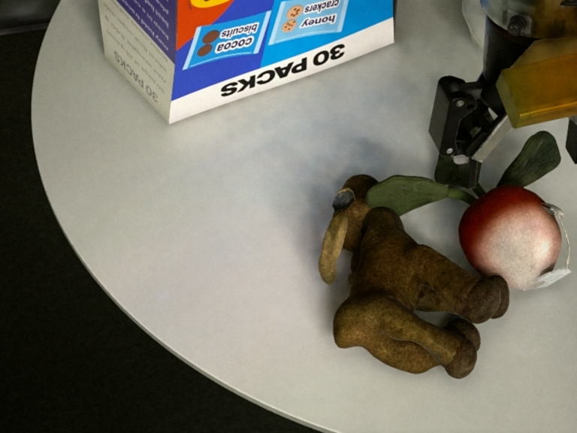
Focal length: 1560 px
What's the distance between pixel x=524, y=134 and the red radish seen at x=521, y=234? ~0.21 m.
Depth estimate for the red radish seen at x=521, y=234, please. ~1.26 m.
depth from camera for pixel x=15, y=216 ~2.86 m.
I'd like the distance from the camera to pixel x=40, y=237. ~2.82 m.
